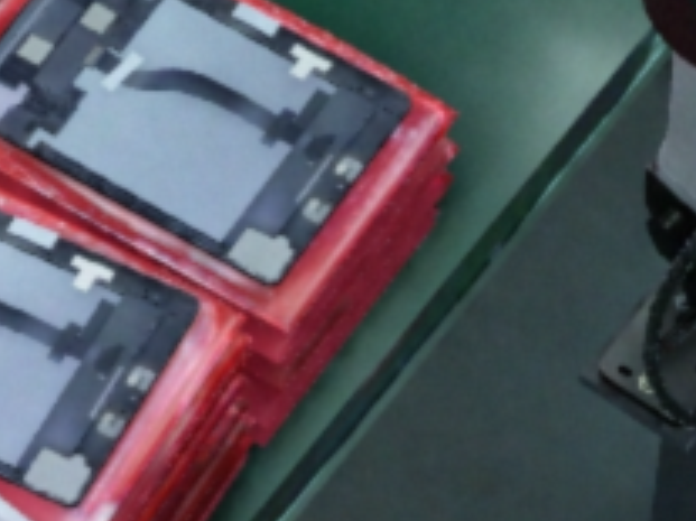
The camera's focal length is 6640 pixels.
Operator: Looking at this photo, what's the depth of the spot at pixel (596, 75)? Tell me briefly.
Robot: Around 14.3 feet.
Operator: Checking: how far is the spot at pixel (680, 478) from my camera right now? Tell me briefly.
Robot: Looks like 14.8 feet.
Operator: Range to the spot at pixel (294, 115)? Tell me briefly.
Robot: Roughly 13.9 feet.
